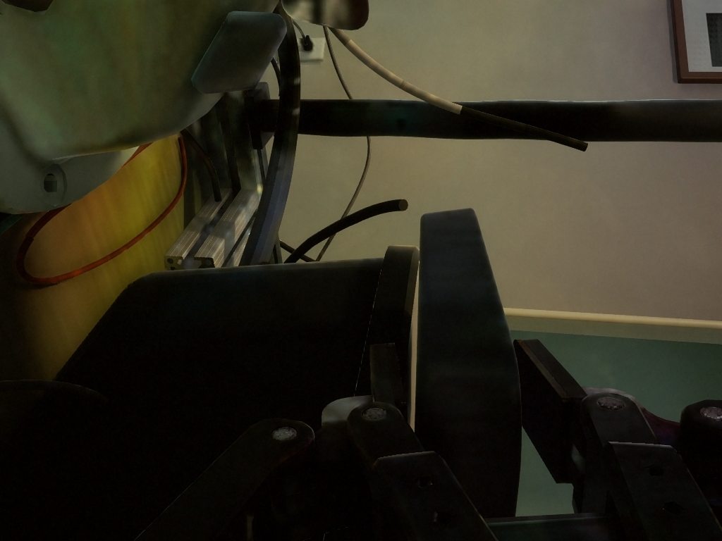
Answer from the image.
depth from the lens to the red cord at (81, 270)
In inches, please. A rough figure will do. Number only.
13
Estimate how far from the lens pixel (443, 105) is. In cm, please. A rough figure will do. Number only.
43
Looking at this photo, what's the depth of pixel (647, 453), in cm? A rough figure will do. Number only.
10
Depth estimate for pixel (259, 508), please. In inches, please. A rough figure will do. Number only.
5
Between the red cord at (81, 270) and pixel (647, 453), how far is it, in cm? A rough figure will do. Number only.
31
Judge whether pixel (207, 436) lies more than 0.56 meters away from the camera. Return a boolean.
False
